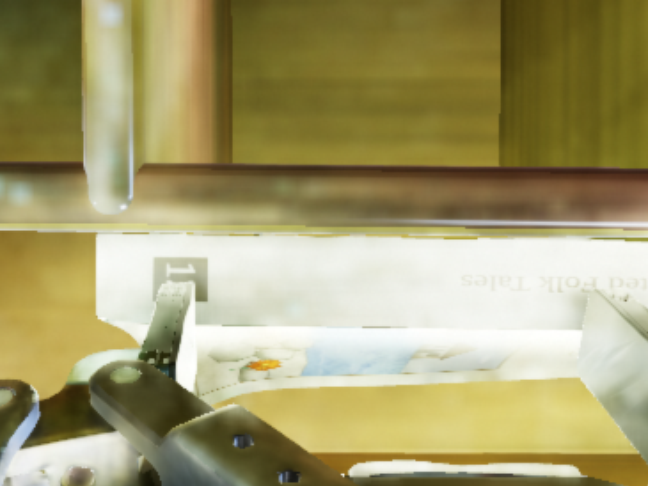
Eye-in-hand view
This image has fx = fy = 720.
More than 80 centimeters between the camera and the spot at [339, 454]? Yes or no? No.
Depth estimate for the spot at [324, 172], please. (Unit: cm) The spot at [324, 172] sits about 7.1 centimeters away.
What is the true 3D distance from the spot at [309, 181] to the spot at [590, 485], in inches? It's about 2.3 inches.
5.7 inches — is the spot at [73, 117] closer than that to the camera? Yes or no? No.
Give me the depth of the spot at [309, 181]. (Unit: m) Roughly 0.071 meters from the viewpoint.
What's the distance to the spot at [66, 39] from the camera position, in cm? About 30.6 centimeters.
